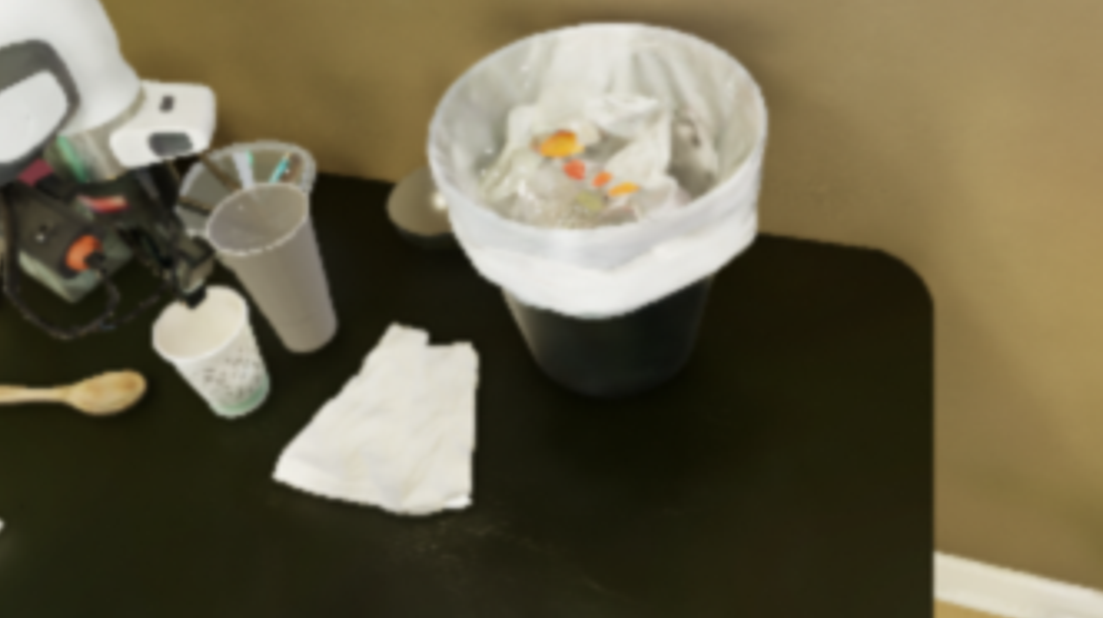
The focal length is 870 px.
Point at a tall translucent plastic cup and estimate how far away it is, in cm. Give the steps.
Location: (270, 230)
Edge pixels: (239, 193), (335, 325)
Span in the image = √((335 − 239)² + (325 − 193)²) = 163 px
Actual span ≈ 17.2 cm
Distance = focal length × actual span / span in the image = 870 × 17.2 / 163 = 91.8 cm
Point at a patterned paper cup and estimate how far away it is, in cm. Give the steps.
Location: (230, 373)
Edge pixels: (189, 380), (249, 320)
Span in the image = √((249 − 189)² + (380 − 320)²) = 85 px
Actual span ≈ 7.6 cm
Distance = focal length × actual span / span in the image = 870 × 7.6 / 85 = 77.8 cm
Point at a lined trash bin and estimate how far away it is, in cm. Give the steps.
Location: (709, 84)
Edge pixels: (452, 222), (763, 103)
Span in the image = √((763 − 452)² + (222 − 103)²) = 333 px
Actual span ≈ 26.8 cm
Distance = focal length × actual span / span in the image = 870 × 26.8 / 333 = 70.0 cm
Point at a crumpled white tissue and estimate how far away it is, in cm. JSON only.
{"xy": [400, 400], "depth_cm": 85.7}
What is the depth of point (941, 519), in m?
1.230
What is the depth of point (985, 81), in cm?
76.6
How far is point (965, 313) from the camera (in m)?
0.956
